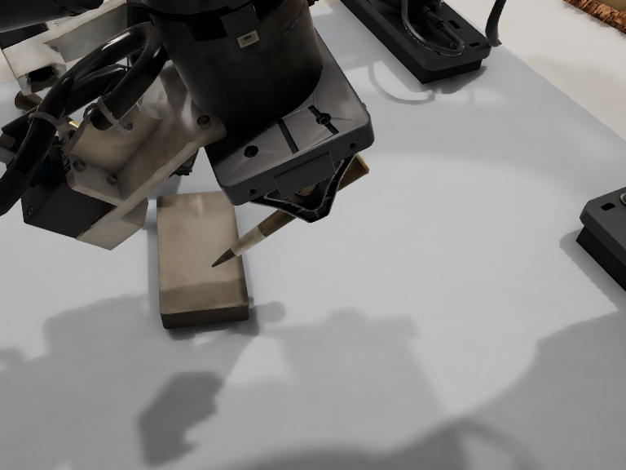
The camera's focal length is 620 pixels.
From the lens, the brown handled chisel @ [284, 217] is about 34 centimetres away.
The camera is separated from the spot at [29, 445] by 32 centimetres.
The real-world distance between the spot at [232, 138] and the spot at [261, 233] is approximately 10 centimetres.
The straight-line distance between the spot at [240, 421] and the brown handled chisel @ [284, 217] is 11 centimetres.
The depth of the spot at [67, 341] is 36 centimetres.
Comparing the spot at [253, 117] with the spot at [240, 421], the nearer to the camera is the spot at [253, 117].
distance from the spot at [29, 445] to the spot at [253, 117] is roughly 22 centimetres
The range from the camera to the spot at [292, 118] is 24 centimetres.
